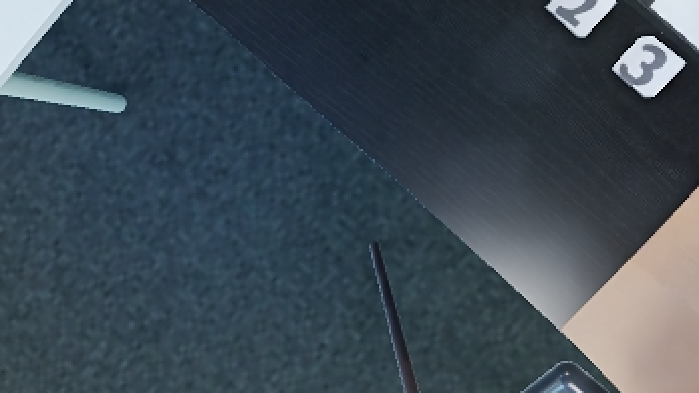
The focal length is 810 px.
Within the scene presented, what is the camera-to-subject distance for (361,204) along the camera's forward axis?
1749 millimetres

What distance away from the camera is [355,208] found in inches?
68.91

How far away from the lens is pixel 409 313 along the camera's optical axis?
175.6cm

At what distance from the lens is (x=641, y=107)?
39.12 inches

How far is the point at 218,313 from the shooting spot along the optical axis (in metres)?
1.778

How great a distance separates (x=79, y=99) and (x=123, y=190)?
1.045 ft

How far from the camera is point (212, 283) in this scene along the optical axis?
177.5cm

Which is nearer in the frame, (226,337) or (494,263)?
(494,263)

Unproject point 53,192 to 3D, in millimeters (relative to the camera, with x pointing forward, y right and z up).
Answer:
(1784, -664, 9)

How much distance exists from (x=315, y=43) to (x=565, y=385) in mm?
845

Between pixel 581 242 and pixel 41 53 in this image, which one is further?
pixel 41 53

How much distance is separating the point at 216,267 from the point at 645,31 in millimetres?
1082

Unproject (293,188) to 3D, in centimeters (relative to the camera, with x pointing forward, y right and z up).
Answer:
(175.5, -12.3, 1.8)

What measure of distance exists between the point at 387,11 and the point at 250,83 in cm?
79.1

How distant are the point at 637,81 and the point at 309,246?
92.1cm

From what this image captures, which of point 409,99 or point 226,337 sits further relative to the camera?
point 226,337

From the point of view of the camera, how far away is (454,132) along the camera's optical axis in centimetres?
100.7

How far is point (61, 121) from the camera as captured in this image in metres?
1.775

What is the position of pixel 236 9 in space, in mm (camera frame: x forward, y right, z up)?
(1013, -144, 239)

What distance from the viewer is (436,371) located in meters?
1.759

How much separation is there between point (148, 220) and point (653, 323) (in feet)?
3.706
